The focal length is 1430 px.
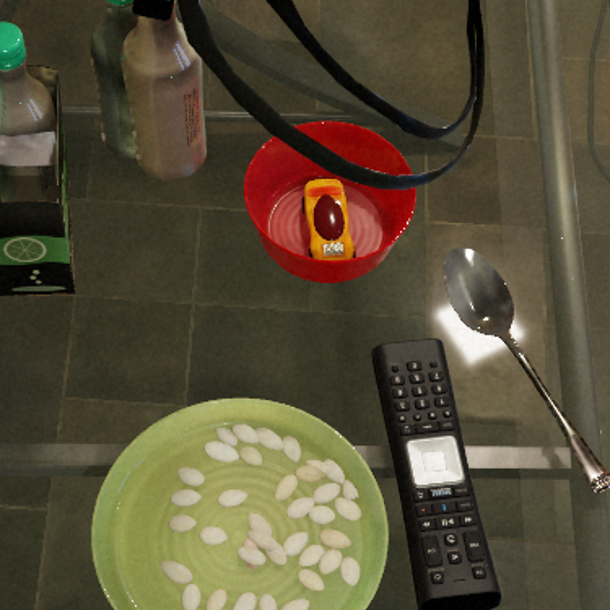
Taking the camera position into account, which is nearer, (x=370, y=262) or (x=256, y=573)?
(x=256, y=573)

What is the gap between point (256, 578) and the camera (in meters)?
0.889

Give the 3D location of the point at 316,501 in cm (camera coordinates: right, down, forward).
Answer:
(0.7, 12.7, 91.7)

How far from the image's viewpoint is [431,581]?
87.0cm

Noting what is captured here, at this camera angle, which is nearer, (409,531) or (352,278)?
(409,531)

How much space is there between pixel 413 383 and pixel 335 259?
0.373 ft

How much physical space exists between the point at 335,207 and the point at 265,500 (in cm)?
22.4

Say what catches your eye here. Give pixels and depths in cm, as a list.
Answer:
- bottle (21, 111): 93.5 cm
- yellow toy car (329, 197): 102.5 cm
- green plate (126, 583): 88.3 cm
- black remote (409, 371): 95.0 cm
- silver spoon (479, 298): 100.6 cm

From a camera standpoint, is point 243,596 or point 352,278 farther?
point 352,278

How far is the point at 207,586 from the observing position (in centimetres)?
88.4

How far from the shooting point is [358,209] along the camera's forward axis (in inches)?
41.14

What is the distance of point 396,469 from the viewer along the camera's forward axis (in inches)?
36.30

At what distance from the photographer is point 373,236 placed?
1033mm

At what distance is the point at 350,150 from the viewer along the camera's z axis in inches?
40.93

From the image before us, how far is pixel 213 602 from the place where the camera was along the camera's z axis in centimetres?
87.6

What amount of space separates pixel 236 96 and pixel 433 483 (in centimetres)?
41.9

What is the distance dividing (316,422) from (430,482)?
84mm

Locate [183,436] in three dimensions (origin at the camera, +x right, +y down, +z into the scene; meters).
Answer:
(-0.080, 0.086, 0.937)
